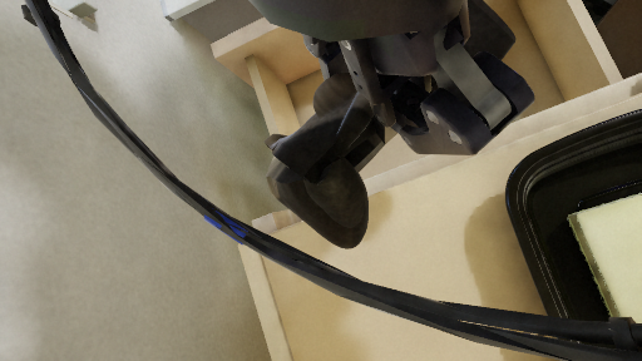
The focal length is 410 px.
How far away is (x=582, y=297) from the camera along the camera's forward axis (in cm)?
28.9

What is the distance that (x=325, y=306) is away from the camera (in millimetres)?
338

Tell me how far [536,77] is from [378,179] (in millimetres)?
272

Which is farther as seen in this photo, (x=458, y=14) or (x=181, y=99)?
(x=181, y=99)

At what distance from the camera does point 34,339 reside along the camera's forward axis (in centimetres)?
25.8

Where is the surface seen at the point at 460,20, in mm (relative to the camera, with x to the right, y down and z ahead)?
(40, -46, 118)

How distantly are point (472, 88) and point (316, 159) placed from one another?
10.1 cm

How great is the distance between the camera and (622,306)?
0.26 meters

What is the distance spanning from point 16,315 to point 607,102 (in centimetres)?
44.6

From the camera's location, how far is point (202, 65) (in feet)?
2.08

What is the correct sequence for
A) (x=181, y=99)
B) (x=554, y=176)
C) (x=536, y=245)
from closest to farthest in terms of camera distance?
(x=536, y=245)
(x=554, y=176)
(x=181, y=99)

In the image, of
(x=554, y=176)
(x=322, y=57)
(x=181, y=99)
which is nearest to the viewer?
(x=322, y=57)

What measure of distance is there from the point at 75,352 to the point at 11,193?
0.12 metres

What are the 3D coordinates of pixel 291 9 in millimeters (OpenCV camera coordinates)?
(-7, -42, 100)

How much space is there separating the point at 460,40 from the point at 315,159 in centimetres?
10.7

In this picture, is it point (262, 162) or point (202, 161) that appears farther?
point (262, 162)

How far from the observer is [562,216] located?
11.70 inches

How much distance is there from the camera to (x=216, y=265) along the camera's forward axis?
1.599 feet

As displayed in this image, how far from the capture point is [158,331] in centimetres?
36.3

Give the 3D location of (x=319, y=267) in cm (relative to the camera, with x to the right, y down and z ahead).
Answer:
(0.0, 2.1, 9.8)

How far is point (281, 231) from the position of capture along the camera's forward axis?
0.35 m

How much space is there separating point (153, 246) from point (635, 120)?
392 millimetres

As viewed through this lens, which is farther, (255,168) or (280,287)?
(255,168)
